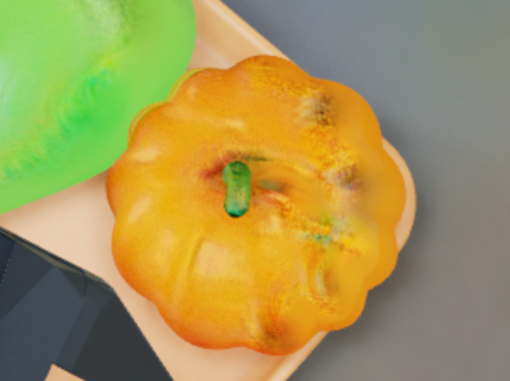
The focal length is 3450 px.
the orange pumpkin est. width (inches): 3.2
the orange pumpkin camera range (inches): 37.6
